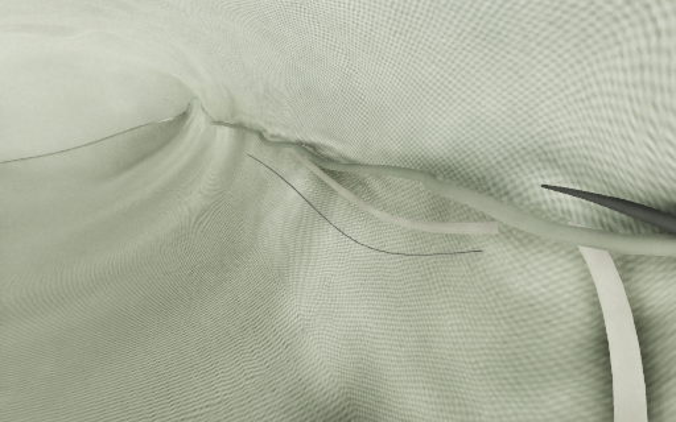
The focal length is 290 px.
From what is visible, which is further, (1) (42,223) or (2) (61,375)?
(1) (42,223)

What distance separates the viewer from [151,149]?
1.922ft

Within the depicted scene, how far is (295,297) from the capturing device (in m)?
0.150

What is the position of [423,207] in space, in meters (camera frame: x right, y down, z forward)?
(0.029, -0.001, 0.099)

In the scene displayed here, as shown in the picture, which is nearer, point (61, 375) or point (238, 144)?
point (61, 375)

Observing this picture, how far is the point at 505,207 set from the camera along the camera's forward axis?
6.7 cm

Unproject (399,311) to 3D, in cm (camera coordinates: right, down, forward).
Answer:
(2.1, 3.5, 10.2)

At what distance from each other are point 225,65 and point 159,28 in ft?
0.162

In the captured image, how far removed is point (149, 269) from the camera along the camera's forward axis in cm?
25.2

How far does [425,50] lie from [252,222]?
16.3 cm

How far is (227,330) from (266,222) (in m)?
0.068

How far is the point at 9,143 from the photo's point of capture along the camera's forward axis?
0.527 metres

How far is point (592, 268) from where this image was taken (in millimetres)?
58

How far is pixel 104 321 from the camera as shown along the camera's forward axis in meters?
0.218

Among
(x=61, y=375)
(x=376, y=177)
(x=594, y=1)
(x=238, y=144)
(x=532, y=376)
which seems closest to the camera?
(x=594, y=1)

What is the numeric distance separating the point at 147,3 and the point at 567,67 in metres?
0.171

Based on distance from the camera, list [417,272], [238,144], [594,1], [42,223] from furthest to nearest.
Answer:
[42,223] > [238,144] > [417,272] > [594,1]

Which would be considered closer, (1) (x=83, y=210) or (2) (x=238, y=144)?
(2) (x=238, y=144)

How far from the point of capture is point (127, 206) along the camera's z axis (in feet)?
1.234

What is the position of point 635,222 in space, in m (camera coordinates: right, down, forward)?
(0.056, 0.002, 0.055)

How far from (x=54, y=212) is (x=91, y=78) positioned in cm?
22.2

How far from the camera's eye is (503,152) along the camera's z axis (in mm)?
73
